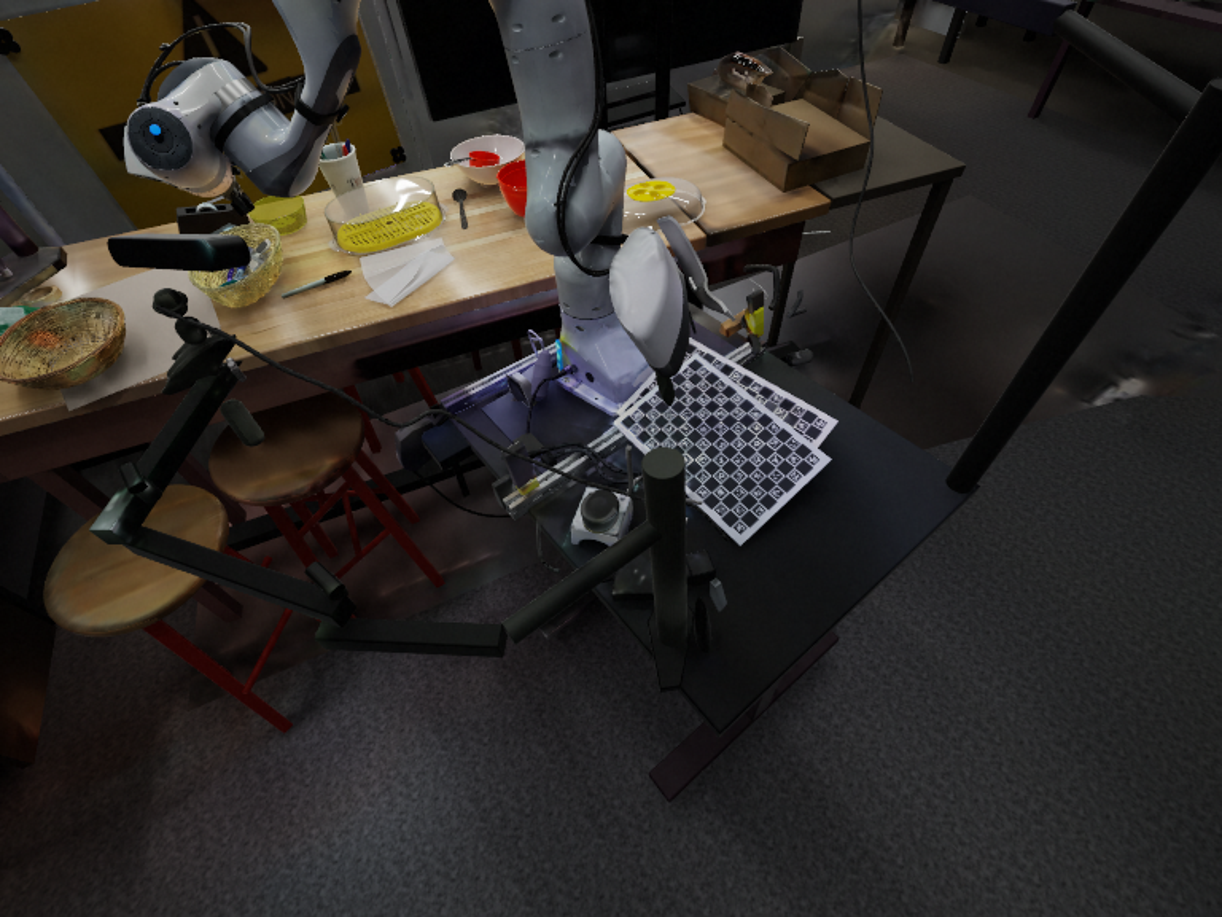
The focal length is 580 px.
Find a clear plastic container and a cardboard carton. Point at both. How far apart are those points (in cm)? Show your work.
Clear plastic container: pixel (403, 198), depth: about 124.4 cm
Cardboard carton: pixel (840, 147), depth: about 131.8 cm
Offset in the image plane: about 98.5 cm
Depth offset = 131.8 - 124.4 = 7.4 cm
Total distance = sqrt(offset in the image plane^2 + depth offset^2) = sqrt(98.5^2 + 7.4^2) = 98.8 cm
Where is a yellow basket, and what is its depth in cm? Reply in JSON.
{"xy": [269, 269], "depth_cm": 112.2}
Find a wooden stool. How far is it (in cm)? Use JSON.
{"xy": [306, 446], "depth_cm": 131.9}
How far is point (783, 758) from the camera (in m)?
1.424
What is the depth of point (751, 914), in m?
1.237
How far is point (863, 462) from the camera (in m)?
0.953
